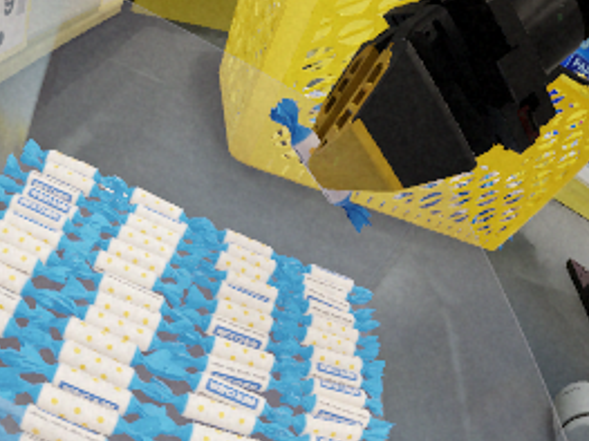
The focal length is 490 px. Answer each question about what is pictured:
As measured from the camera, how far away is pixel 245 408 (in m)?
0.232

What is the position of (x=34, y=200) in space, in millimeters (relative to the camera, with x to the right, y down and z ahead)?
(-153, -9, 261)

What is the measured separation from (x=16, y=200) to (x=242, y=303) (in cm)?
14.7

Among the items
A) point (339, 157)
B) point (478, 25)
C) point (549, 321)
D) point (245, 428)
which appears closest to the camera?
point (478, 25)

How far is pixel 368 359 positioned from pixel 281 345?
67 mm

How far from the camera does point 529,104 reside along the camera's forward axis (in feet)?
0.597

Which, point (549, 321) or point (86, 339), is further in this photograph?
point (549, 321)

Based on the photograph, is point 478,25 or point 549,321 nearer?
point 478,25

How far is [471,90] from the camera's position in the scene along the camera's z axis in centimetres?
19.6

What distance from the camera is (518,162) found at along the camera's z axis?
0.491 meters

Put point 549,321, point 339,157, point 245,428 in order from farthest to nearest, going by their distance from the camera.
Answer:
1. point 549,321
2. point 245,428
3. point 339,157

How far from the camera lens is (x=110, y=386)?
0.199 m

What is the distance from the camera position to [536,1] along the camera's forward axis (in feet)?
0.589

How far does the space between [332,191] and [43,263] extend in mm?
154

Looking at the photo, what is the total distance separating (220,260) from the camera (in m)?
0.308

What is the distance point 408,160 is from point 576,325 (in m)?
0.499

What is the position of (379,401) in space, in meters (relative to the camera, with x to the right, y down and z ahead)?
(0.054, 0.113, 0.289)

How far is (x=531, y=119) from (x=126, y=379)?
20.6 centimetres

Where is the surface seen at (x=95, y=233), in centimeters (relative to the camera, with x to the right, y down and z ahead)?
(-11.4, 1.0, 26.6)

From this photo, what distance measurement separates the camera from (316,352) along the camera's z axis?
0.932ft

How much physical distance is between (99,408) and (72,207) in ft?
0.432

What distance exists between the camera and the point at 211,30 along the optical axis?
2.472 feet
